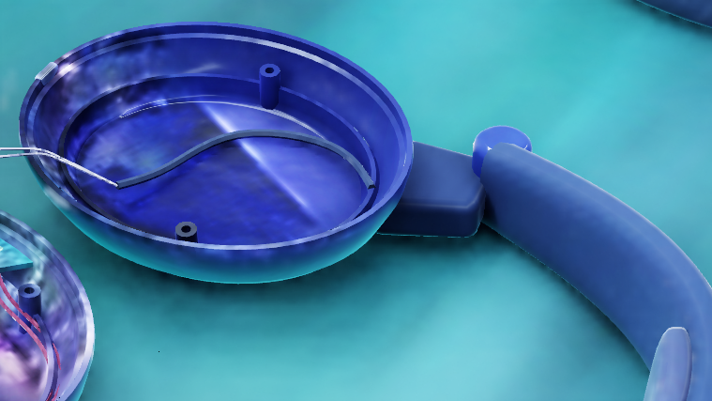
1. What depth would a depth sensor at the camera report for the dark blue headphones at pixel (112, 113)?
Estimated at 49.0 centimeters.
2. Along the viewing direction, how far away is the spot at (542, 331)?
46.1 centimeters, roughly.
3. At what distance from the camera does the spot at (497, 387) appear?
44.8 centimeters from the camera.
4. So how far away from us is the spot at (626, 34) in this picture?
54.5 centimeters, roughly.
5. Compute the depth of the spot at (553, 193) in camera coordinates.
Estimated at 46.1 centimeters.
6. Give the depth of the spot at (307, 118) relative to the camera.
48.8 centimeters or so.
7. I'm wondering how far the spot at (542, 331) is from the spot at (307, 118).
Straight line: 7.0 centimeters.
